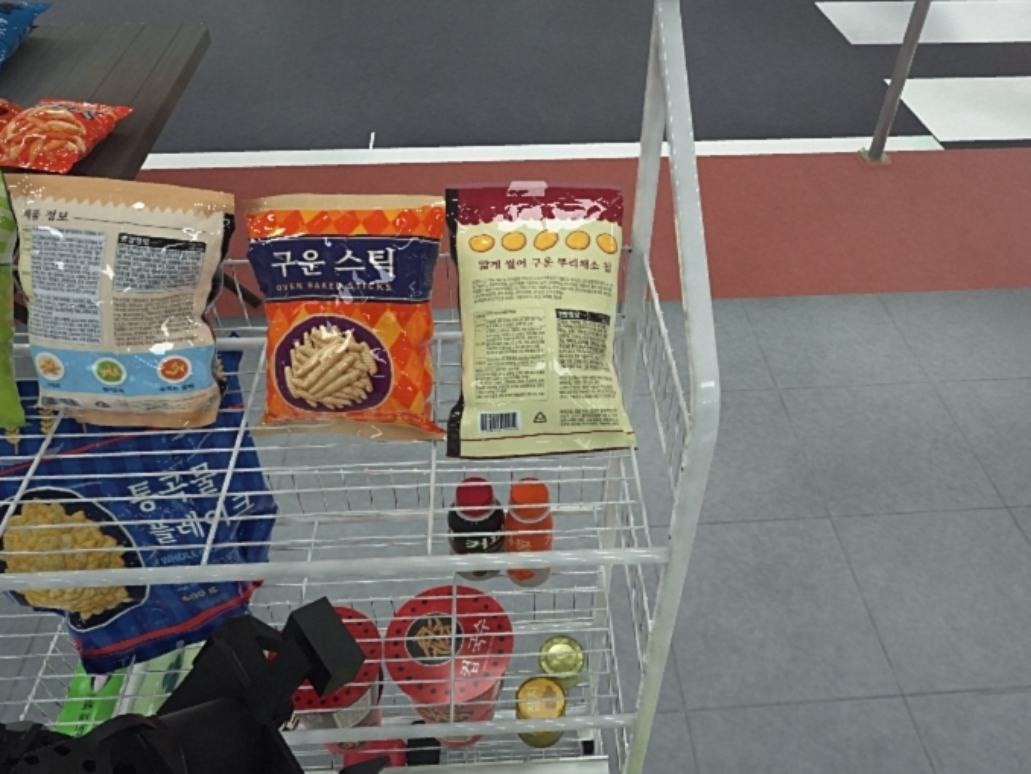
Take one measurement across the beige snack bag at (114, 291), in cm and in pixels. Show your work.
Physical span ~ 20.8 cm
Endpoints: (108, 425), (120, 179)
Span in pixels = sqrt((120 - 108)**2 + (425 - 179)**2) = 246 px
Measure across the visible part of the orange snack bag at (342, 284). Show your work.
Physical span ~ 20.0 cm
Endpoints: (342, 194), (344, 434)
Span in pixels = sqrt((344 - 342)**2 + (434 - 194)**2) = 240 px
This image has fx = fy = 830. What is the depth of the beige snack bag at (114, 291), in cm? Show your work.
Distance = focal length * physical span / span in pixels = 830 * 20.8 / 246 = 70.2 cm
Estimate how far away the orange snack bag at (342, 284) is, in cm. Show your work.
Distance = focal length * physical span / span in pixels = 830 * 20.0 / 240 = 69.2 cm
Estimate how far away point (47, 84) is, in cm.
161.4
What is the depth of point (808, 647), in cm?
153.4
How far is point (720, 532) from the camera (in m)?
1.721
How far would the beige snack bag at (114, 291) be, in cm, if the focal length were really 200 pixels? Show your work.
Distance = focal length * physical span / span in pixels = 200 * 20.8 / 246 = 16.9 cm
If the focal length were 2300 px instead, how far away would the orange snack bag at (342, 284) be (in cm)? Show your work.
Distance = focal length * physical span / span in pixels = 2300 * 20.0 / 240 = 191.7 cm
